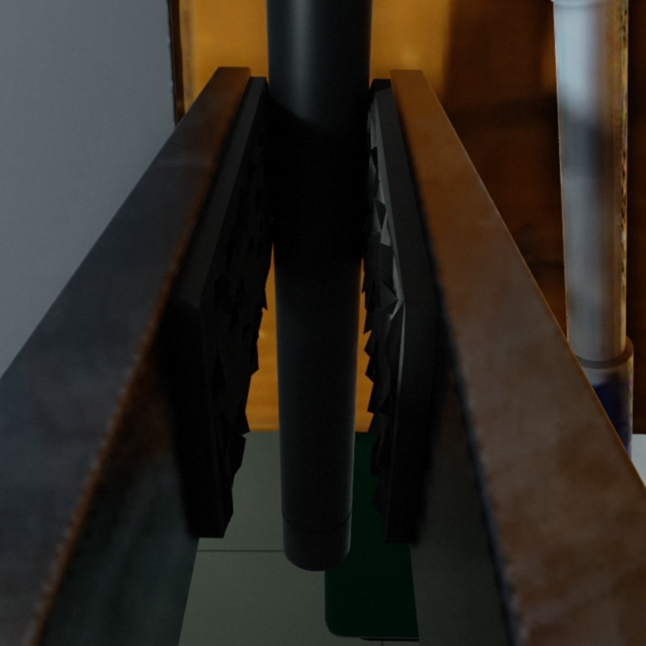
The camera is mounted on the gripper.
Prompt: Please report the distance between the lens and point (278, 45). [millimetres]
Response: It's about 77 mm away.

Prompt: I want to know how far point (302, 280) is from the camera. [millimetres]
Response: It's about 91 mm away.

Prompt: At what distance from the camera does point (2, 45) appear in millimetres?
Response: I'd estimate 110 mm.

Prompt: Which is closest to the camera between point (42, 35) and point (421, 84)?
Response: Point (421, 84) is the nearer one.

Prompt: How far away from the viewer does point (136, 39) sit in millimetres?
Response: About 109 mm.

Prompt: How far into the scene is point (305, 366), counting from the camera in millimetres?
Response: About 98 mm.

